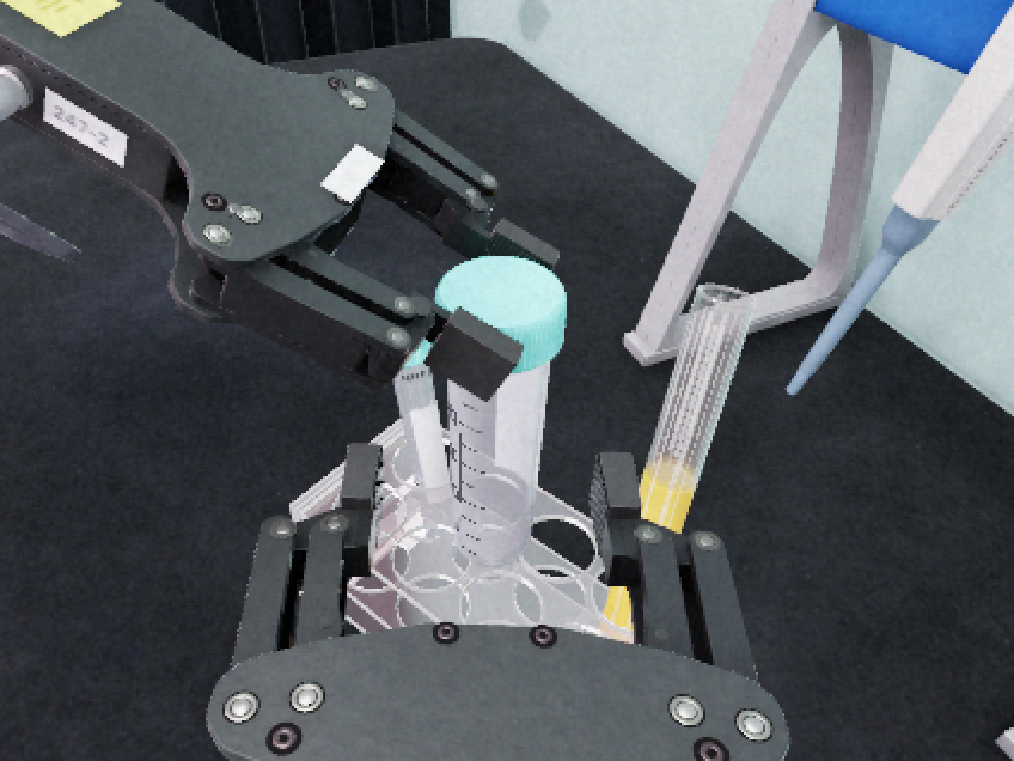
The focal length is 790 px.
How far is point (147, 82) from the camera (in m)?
0.18
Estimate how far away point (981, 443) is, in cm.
44.5
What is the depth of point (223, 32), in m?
0.94
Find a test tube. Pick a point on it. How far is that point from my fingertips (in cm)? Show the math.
Where the fingertips would meet: at (489, 455), depth ≈ 18.5 cm
Test tube: at (694, 408), depth ≈ 25.3 cm
Forward = object depth − fingertip depth = 25.3 − 18.5 = 6.8 cm
Right of the fingertips ≈ 6.9 cm
Down from the fingertips ≈ -1.0 cm
Distance = √(forward² + right² + down²) = √(6.8² + 6.9² + (-1.0)²) = 9.7 cm
